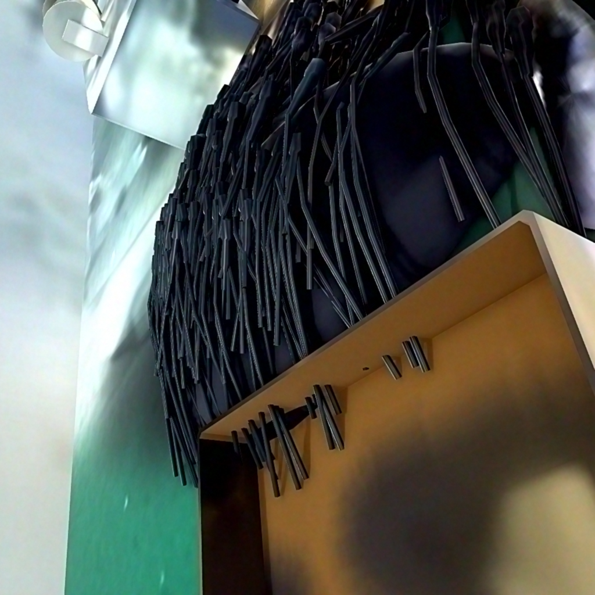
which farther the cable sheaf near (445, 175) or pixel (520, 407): The cable sheaf near (445, 175).
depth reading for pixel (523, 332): 275 millimeters.
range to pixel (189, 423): 460 millimeters.
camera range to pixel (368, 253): 324 millimeters.
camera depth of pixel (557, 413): 253 millimeters.
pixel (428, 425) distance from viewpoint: 309 millimeters.
